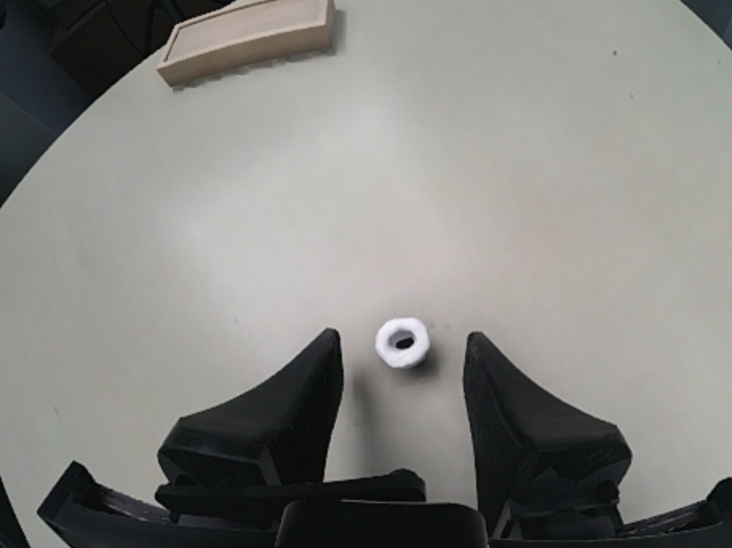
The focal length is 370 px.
the white hollow cylinder span across	18 millimeters
the wooden box at (210, 50)–the white hollow cylinder at (414, 326) distance	192 millimeters
nearest to cam (the wooden box at (210, 50)|the white hollow cylinder)	The white hollow cylinder
